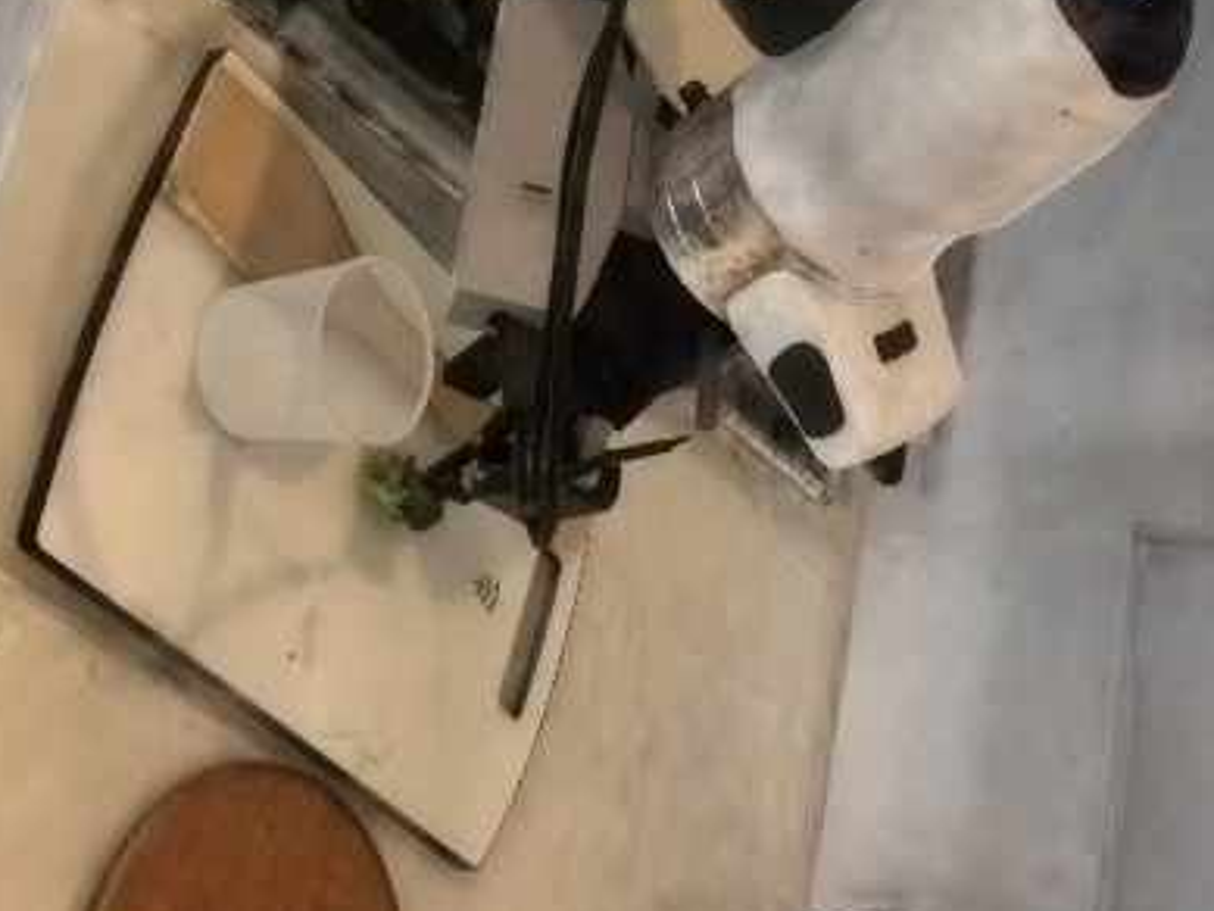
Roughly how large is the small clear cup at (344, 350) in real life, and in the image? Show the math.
True size ≈ 8.8 cm
Edges: (194, 350), (433, 350)
Size in the image = 433 - 194 = 239 px
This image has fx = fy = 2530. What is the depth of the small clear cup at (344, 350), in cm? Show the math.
Depth = focal length × true size / size in the image = 2530 × 8.8 / 239 = 93.2 cm
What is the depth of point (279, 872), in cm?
94.7
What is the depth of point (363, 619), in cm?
99.7
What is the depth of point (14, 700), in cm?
85.7
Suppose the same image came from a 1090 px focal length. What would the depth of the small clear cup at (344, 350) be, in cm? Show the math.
Depth = focal length × true size / size in the image = 1090 × 8.8 / 239 = 40.1 cm
